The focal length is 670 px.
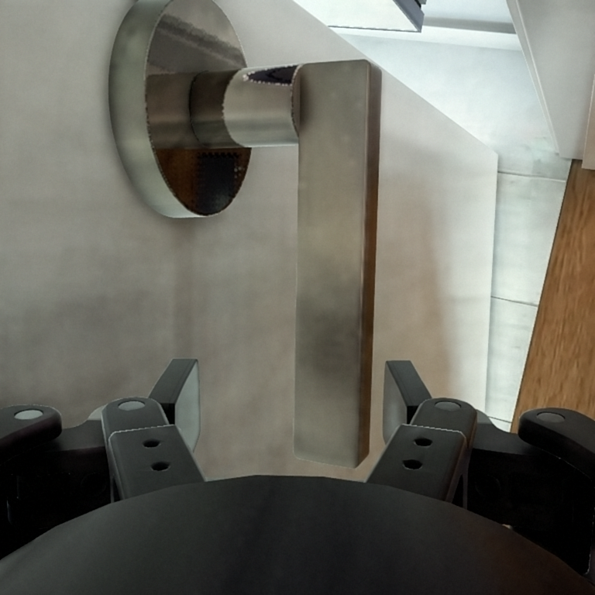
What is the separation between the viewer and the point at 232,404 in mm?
264

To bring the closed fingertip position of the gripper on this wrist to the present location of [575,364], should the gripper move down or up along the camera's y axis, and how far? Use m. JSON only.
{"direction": "down", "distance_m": 0.080}

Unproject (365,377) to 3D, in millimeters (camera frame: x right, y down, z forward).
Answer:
(20, 24, 199)

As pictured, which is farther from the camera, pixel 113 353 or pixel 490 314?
pixel 490 314

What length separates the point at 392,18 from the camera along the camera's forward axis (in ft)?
2.44

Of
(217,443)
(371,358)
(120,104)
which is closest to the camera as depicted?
(120,104)

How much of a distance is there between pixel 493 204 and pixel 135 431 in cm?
99.7

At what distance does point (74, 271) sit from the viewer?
0.18m

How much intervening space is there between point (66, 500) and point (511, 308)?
1.04m

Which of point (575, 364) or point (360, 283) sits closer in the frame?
point (360, 283)

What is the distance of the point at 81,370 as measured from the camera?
18.0 cm

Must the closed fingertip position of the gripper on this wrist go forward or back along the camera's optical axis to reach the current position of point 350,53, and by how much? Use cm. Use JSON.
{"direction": "forward", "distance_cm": 18.5}

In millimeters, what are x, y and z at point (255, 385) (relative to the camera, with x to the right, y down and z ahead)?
(-18, 37, 282)

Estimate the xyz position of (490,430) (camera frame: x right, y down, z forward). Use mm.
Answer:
(41, 28, 141)

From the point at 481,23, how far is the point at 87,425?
0.97 meters

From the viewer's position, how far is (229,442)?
0.865 ft

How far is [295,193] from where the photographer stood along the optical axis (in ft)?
1.02

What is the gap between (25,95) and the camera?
0.16 meters

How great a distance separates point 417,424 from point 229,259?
14.2 cm

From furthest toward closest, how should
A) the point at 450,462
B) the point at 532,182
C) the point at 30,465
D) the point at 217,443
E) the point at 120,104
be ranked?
the point at 532,182 > the point at 217,443 > the point at 120,104 > the point at 30,465 > the point at 450,462

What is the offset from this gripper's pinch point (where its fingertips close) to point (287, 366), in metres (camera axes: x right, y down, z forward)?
(-0.003, 0.006, 0.129)

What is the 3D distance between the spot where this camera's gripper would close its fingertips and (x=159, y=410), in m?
0.06

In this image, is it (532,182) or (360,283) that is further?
(532,182)

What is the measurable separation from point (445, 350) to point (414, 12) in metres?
0.37

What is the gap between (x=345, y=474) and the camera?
40.9 centimetres

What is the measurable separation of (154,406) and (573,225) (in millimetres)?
1022

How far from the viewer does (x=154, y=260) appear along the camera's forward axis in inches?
8.23
